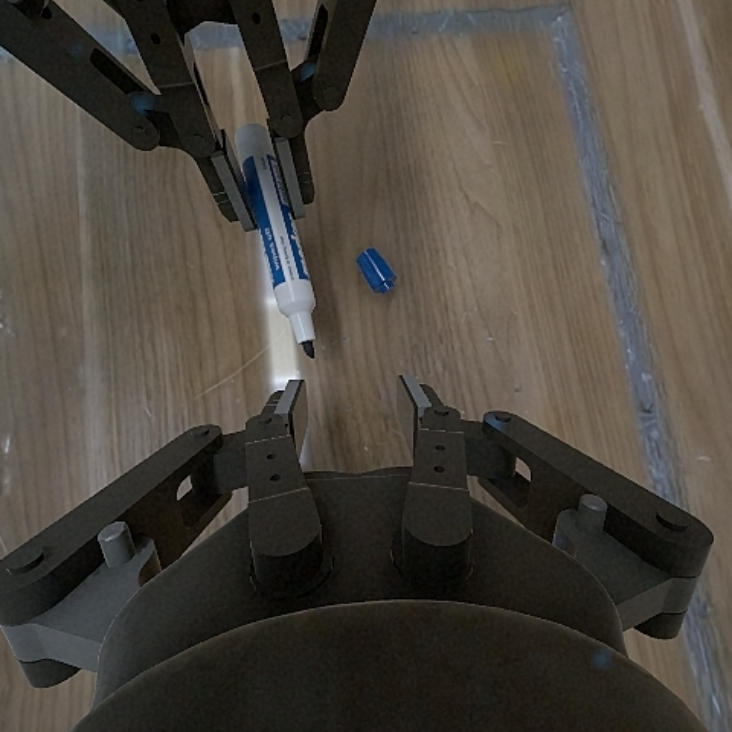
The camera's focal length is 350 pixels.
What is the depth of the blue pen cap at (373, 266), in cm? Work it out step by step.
True size ≈ 3.1 cm
Edges: (363, 251), (390, 292)
Apparent size = √((390 - 363)² + (292 - 251)²) = 49 px
Distance from the camera = focal length × true size / apparent size = 350 × 3.1 / 49 = 22.1 cm
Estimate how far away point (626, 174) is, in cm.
24.7
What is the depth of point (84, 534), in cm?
6.9
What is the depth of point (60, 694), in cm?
19.7
